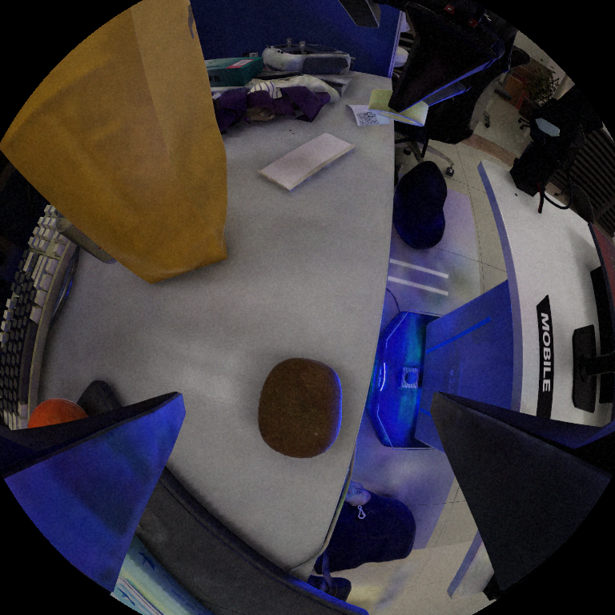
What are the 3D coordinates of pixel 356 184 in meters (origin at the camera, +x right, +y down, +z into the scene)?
(0.057, -0.143, 0.250)

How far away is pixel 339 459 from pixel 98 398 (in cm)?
23.8

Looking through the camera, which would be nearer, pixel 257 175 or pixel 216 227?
pixel 216 227

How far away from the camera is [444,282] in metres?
1.01

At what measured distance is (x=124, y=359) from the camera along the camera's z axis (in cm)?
19.7

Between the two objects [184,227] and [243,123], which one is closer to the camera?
[184,227]

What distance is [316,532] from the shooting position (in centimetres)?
15.0

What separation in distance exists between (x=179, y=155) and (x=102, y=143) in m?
0.06

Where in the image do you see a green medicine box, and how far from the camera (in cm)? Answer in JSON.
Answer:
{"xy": [243, 74], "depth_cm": 22.1}

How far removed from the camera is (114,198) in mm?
96

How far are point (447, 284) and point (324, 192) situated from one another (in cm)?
99.5

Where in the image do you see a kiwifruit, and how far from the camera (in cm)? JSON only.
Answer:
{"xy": [313, 407], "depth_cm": 13.7}

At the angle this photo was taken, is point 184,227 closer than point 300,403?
No

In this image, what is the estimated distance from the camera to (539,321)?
0.621 ft

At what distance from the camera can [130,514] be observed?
3.4cm

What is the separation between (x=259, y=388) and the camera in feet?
0.62

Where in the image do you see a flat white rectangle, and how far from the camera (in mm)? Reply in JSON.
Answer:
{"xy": [317, 151], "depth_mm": 263}

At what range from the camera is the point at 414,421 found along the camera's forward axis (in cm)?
71.3

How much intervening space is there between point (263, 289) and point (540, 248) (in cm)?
37.6

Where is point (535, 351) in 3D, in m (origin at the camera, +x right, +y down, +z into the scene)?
(0.257, 0.049, 0.181)
